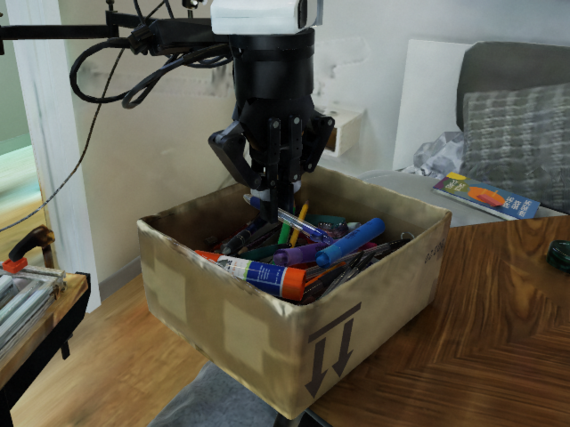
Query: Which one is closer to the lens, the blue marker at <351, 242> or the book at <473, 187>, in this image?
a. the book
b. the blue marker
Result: b
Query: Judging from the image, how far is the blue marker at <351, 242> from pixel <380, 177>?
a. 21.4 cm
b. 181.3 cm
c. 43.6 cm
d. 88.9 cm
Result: d
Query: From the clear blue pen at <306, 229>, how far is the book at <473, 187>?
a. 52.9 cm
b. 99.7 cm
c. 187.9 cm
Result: b
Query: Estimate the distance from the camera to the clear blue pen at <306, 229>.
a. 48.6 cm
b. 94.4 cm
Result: a
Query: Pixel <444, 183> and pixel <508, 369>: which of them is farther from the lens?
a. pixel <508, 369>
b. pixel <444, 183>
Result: b
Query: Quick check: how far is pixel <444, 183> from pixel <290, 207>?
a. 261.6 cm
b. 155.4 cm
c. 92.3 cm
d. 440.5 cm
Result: c
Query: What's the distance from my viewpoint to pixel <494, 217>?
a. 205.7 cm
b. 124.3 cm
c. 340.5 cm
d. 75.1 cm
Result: b
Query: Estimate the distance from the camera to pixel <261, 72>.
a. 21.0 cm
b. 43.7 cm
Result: b
